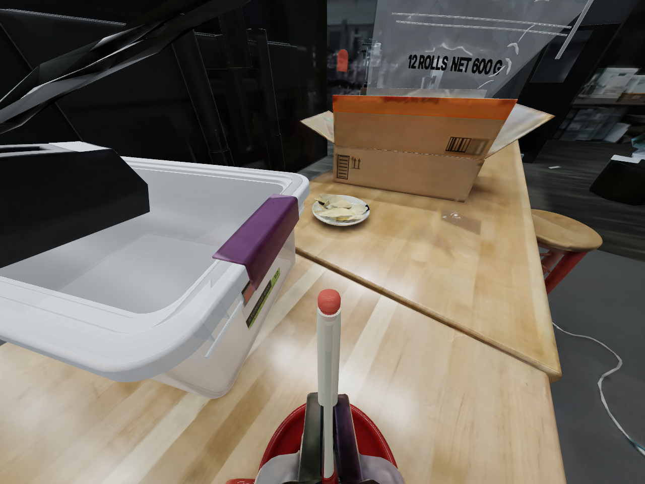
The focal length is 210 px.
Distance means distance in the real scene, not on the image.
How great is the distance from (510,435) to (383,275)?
22.0 centimetres

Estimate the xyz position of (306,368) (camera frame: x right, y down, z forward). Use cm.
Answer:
(-1.9, 15.2, 24.6)

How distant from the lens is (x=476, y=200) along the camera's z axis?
22.48 inches

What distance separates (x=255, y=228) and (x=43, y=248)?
0.17m

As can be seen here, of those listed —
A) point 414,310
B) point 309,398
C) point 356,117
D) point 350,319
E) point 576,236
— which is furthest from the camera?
point 576,236

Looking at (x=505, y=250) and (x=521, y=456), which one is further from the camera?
(x=505, y=250)

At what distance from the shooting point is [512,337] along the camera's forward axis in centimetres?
27.5

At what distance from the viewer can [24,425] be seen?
205 mm

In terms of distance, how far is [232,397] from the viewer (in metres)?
0.22

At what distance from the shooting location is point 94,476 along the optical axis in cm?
18.0

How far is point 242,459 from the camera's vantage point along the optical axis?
7.40 inches

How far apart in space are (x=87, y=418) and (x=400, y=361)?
34.2 centimetres

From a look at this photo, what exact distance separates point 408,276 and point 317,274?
16.0 centimetres

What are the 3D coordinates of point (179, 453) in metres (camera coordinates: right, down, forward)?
(-0.133, 0.196, 0.191)

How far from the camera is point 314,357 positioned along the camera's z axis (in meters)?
0.26

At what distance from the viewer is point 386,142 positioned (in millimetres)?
537

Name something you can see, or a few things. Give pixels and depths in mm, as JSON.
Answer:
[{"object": "brown cardboard box", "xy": [375, 119], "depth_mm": 505}, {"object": "stool", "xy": [546, 228], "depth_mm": 986}, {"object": "plastic storage box", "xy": [208, 366], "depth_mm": 177}]

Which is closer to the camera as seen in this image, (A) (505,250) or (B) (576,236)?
(A) (505,250)
